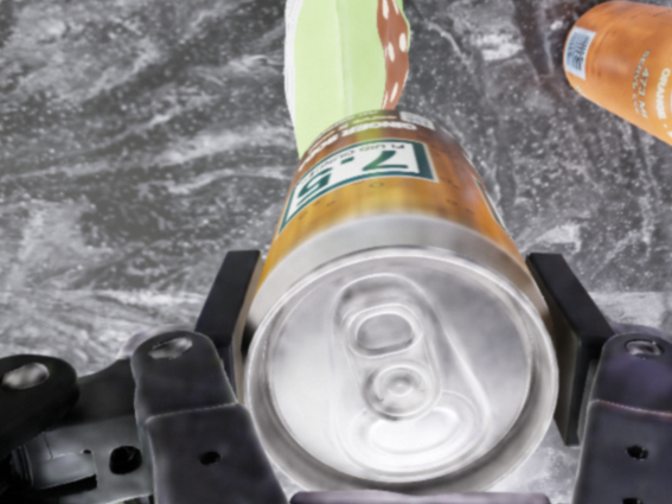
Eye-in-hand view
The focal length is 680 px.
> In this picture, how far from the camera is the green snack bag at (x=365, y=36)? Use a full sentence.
The distance between the lens and the green snack bag at (x=365, y=36) is 29.8 centimetres.
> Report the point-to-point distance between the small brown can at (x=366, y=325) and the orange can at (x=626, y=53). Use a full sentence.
Measured in 3D, the distance from the small brown can at (x=366, y=325) to the orange can at (x=626, y=53) is 30.0 centimetres.
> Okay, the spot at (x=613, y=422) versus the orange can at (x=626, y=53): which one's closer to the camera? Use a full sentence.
In the comparison between the spot at (x=613, y=422) and the orange can at (x=626, y=53), the closer to the camera is the spot at (x=613, y=422).
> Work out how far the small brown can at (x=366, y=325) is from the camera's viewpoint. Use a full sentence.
From the lens, the small brown can at (x=366, y=325) is about 11.5 centimetres away.
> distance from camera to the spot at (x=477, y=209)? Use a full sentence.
The depth of the spot at (x=477, y=209) is 12.9 centimetres.
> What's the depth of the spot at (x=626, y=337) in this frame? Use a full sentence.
The spot at (x=626, y=337) lies at roughly 10.4 centimetres from the camera.
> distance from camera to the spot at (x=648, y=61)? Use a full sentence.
The scene depth at the spot at (x=648, y=61) is 32.3 centimetres.
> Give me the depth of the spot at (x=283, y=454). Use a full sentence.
The depth of the spot at (x=283, y=454) is 12.5 centimetres.
